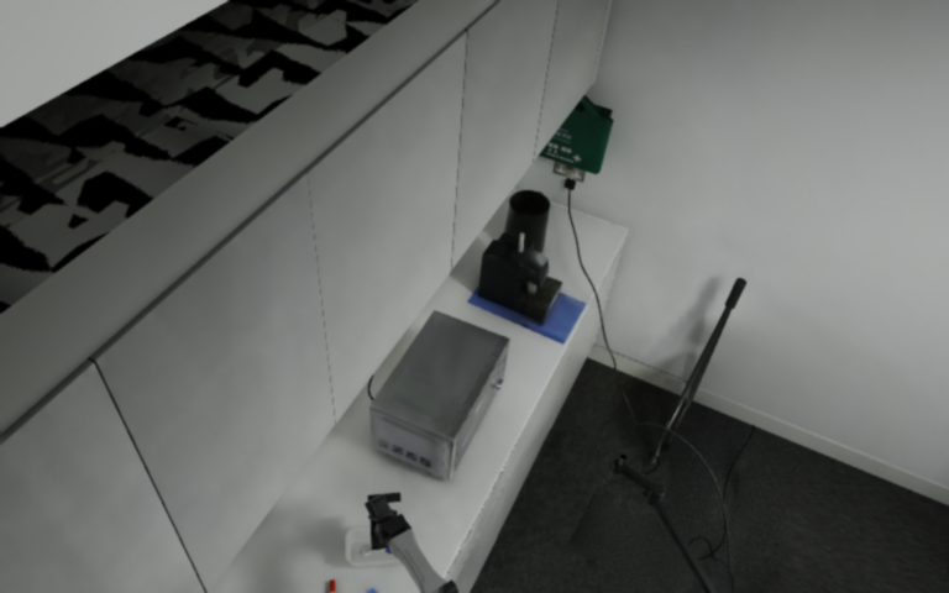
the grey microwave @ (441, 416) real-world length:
0.50 metres.
